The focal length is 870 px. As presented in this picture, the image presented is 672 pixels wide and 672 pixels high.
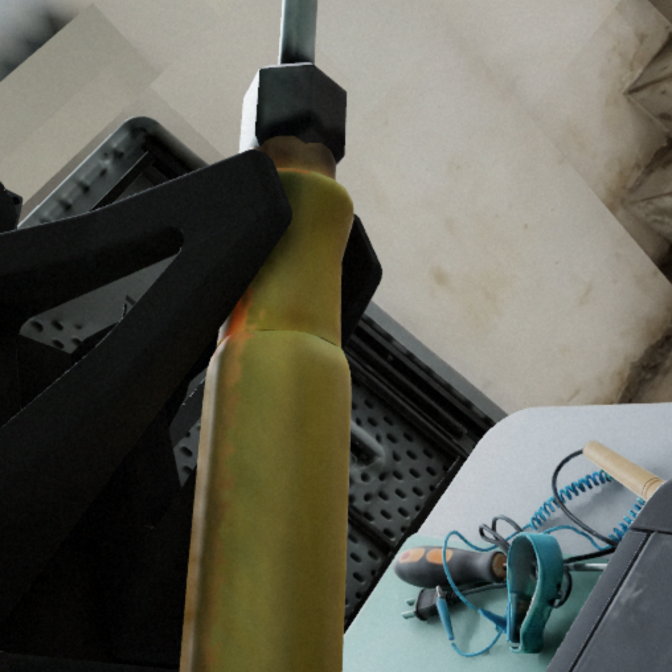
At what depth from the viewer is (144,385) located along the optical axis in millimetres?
116

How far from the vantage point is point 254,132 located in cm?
12.8

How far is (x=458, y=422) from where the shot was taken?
154.7cm

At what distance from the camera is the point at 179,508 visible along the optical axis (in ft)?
0.465

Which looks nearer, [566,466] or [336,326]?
[336,326]

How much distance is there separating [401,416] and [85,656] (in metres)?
1.395

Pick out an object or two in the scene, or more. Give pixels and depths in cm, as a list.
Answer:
- soldering iron (632, 482): 59.4 cm

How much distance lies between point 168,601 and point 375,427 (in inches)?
54.01

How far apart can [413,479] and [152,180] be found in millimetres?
678

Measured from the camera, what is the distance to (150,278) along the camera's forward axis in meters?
1.452

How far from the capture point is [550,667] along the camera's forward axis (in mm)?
315

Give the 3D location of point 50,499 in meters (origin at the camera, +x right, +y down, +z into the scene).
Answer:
(-0.039, 0.022, 0.117)

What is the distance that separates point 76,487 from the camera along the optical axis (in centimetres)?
11.9

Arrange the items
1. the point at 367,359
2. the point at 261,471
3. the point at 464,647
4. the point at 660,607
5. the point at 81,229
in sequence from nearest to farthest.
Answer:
the point at 261,471
the point at 81,229
the point at 660,607
the point at 464,647
the point at 367,359

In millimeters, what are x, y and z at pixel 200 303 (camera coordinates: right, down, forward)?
(-18, -4, 115)

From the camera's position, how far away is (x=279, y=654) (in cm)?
10.0

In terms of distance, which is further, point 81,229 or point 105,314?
point 105,314
